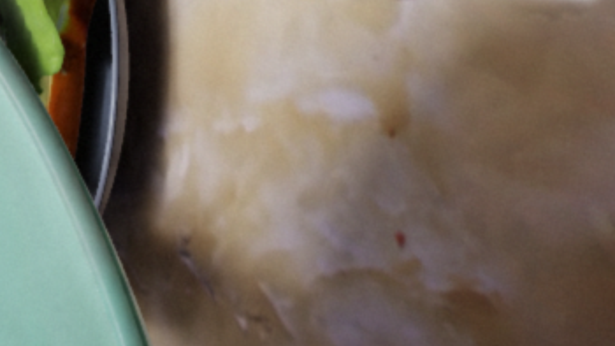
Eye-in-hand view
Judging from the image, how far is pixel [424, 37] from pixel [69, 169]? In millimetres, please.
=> 180 millimeters
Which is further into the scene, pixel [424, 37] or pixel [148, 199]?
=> pixel [148, 199]
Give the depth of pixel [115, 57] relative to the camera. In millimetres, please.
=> 322 millimeters
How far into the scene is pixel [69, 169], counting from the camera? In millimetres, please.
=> 88 millimeters
